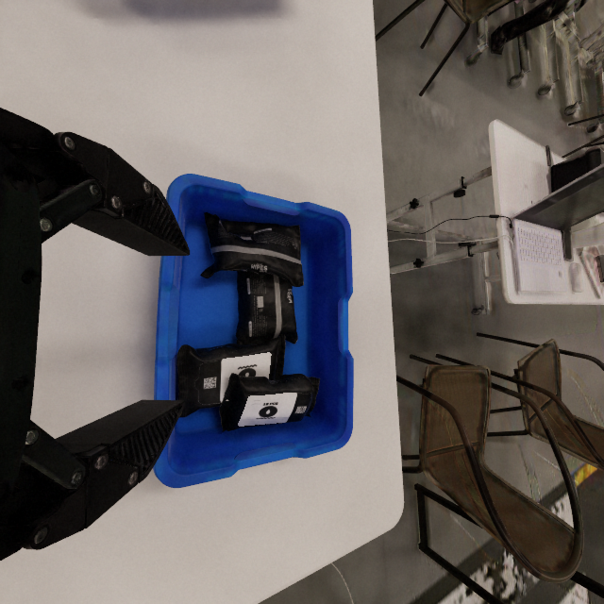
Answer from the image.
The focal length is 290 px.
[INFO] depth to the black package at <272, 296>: 38 cm.
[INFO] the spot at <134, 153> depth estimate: 35 cm.
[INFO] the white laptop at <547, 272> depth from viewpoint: 99 cm.
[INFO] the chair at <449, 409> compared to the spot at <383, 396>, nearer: The spot at <383, 396>.
